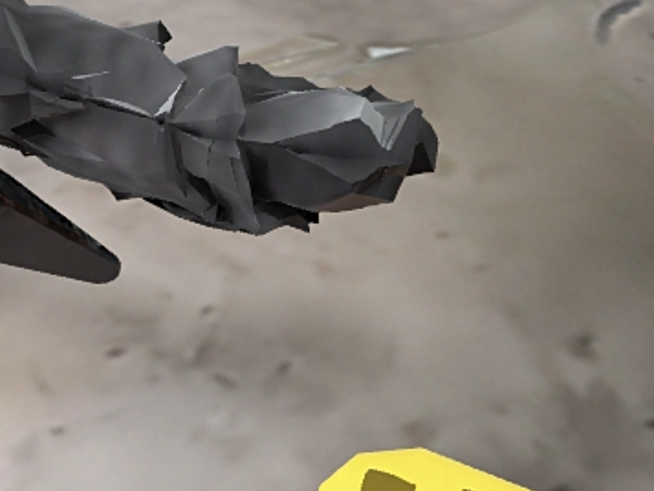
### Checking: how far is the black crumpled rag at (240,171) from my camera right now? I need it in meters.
approx. 0.202 m

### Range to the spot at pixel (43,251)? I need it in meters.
approx. 0.224 m

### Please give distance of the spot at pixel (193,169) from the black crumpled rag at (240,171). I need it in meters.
approx. 0.010 m

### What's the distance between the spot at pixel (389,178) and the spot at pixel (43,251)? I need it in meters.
approx. 0.074 m

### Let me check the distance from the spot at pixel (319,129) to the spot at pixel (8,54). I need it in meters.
approx. 0.059 m

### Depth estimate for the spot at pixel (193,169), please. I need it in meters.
approx. 0.206 m

